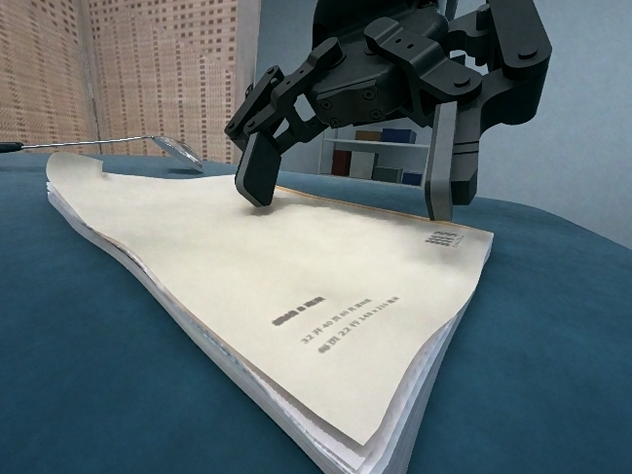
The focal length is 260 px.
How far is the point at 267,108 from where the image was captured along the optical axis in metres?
0.145

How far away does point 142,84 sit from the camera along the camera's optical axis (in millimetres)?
590

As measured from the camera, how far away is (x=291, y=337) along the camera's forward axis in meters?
0.048

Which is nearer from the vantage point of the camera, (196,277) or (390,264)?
(196,277)

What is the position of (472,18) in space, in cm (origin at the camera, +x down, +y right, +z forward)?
(-9.7, 7.0, 11.1)

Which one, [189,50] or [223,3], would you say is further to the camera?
[189,50]

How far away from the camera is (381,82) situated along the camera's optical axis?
0.114 m

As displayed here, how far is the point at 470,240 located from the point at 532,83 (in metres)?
0.062

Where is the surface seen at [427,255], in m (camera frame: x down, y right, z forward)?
(0.007, 0.043, 0.101)

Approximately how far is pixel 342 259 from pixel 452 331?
0.125 feet

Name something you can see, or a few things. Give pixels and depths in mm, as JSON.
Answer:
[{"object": "white booklet", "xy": [289, 337], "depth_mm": 48}]

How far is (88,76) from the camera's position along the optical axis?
636mm

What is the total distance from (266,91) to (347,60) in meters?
0.057

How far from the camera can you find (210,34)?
0.495 meters

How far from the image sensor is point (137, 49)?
1.874 feet

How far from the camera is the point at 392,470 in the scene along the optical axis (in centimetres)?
3.4

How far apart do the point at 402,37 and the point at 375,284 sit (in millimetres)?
107

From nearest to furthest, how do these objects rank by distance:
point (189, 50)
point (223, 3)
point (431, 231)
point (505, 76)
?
point (505, 76)
point (431, 231)
point (223, 3)
point (189, 50)
